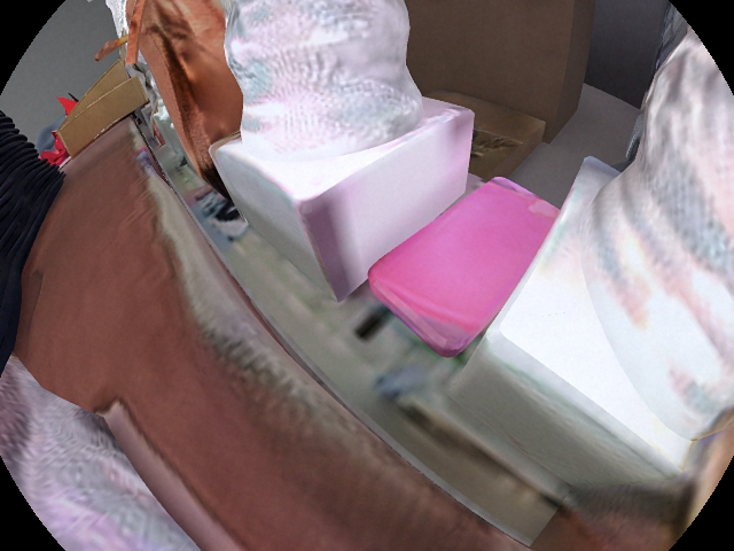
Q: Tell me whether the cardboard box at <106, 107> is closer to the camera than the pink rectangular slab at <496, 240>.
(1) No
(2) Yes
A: 1
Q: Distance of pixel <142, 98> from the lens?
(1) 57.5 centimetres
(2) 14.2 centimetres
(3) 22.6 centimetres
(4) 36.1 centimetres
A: 4
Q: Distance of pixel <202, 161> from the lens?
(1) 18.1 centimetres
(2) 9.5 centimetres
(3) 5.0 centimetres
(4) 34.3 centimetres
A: 1
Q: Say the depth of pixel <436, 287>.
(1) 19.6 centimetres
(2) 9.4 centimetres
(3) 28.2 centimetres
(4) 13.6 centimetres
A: 4
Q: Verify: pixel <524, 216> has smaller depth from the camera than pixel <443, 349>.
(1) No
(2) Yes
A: 1
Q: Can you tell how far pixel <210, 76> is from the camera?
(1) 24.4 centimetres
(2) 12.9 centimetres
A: 2
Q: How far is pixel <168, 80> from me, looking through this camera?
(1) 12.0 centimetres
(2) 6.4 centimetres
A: 1
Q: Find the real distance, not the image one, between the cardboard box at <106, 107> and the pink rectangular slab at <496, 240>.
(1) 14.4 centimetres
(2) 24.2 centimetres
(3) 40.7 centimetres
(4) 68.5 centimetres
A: 4
